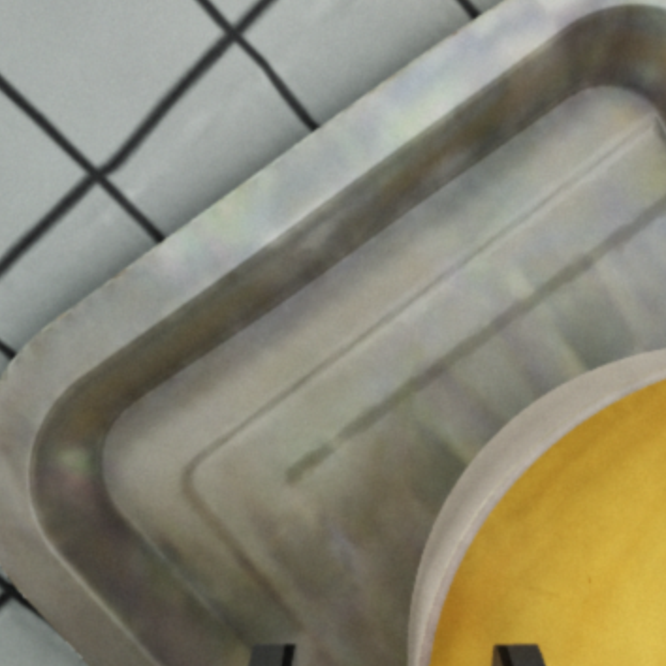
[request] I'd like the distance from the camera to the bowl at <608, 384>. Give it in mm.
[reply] about 167 mm
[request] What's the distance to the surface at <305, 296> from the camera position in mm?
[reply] about 209 mm
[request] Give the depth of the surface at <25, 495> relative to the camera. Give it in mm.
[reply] about 192 mm
